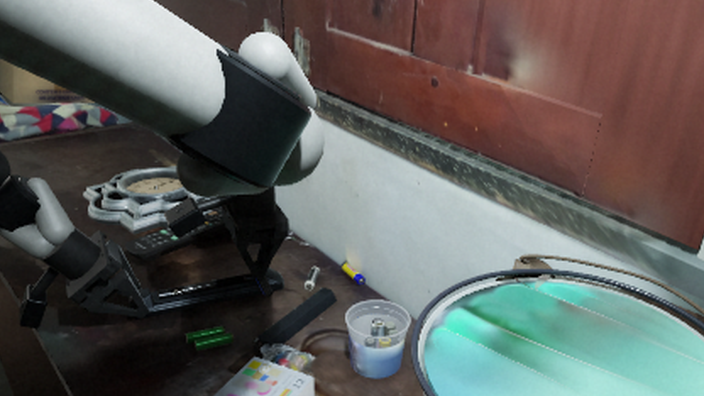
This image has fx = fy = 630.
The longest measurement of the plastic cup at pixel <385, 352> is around 4.1 inches.
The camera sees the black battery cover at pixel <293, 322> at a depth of 34.2 inches.
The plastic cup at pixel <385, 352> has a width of 2.7 inches.
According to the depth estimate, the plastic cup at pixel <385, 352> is 30.5 inches from the camera.
